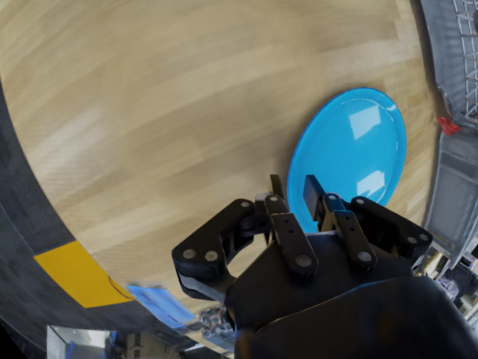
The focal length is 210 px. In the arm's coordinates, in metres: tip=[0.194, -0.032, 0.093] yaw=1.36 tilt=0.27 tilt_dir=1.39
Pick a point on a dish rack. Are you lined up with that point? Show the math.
Dish rack: pixel (466, 77)
Where the gripper would land: (281, 176)
Error right in the image ≈ 0.257 m
Error up in the image ≈ 0.135 m
Image right, in the arm's axes = (cos(yaw), sin(yaw)) = (cos(1.36), sin(1.36)) = (0.209, 0.978)
Image up, in the arm's axes = (-sin(yaw), cos(yaw)) = (-0.978, 0.209)
Move = error right × image right + error up × image up = 0.257 × (0.209, 0.978) + 0.135 × (-0.978, 0.209) = (-0.078, 0.280) m
Goal = tip + move = (0.194, -0.032) + (-0.078, 0.280) = (0.116, 0.248) m
Length of the move = √((-0.078)² + 0.280²) = 0.291 m
Lined up (within 0.02 m)? 0.291 ≥ 0.02, so no
